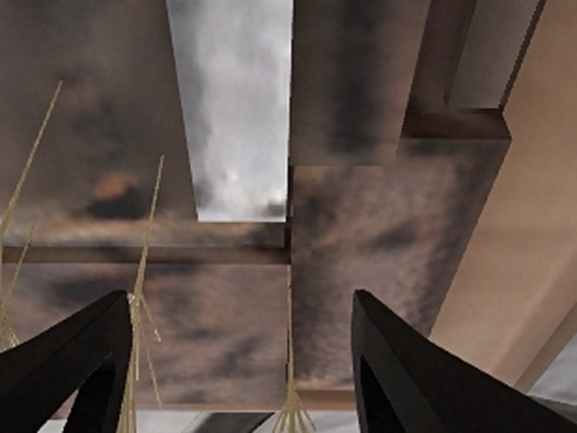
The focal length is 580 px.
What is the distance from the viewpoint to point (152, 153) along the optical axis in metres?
0.18

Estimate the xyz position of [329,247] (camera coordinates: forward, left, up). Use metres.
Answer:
(0.222, -0.016, -0.012)

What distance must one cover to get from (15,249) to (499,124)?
18.0 cm

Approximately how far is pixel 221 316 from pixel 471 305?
0.463 ft

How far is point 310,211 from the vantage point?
0.21 metres

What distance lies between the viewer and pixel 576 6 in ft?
0.58

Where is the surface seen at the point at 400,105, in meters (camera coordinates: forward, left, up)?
(0.168, -0.033, 0.032)

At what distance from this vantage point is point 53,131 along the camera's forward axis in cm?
17.5

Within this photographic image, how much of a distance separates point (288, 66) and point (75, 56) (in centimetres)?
5.9

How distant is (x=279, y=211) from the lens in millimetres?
187

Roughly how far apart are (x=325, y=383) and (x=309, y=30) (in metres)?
0.22

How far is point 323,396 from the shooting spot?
1.273ft

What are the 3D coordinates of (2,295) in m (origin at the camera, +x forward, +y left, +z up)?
(0.230, 0.115, -0.032)

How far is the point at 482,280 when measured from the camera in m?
0.29

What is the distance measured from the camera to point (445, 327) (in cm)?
32.6

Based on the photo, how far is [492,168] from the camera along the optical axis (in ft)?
0.63
